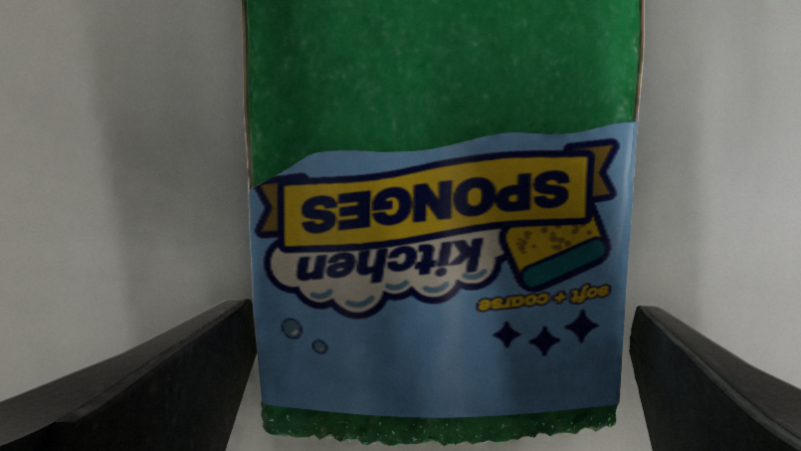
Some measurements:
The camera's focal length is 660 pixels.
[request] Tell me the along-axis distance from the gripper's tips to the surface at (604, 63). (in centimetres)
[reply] 1.4 centimetres
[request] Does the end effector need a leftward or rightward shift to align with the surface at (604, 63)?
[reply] right
